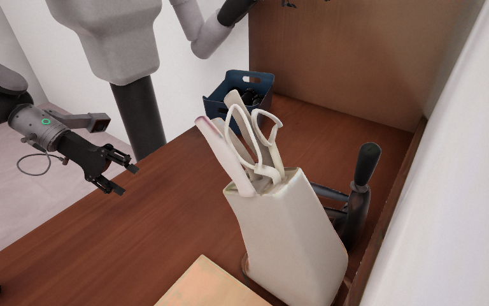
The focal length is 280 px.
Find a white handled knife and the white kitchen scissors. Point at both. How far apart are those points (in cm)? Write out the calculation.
White handled knife: pixel (242, 185), depth ≈ 36.7 cm
White kitchen scissors: pixel (279, 175), depth ≈ 37.0 cm
Gap in the image plane ≈ 5.0 cm
Depth gap = 37.0 - 36.7 = 0.3 cm
Straight-line distance = √(gap in the image plane² + depth gap²) = √(5.0² + 0.3²) = 5.0 cm
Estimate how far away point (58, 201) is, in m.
1.651
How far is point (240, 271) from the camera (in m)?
0.496
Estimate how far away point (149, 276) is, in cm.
49.2
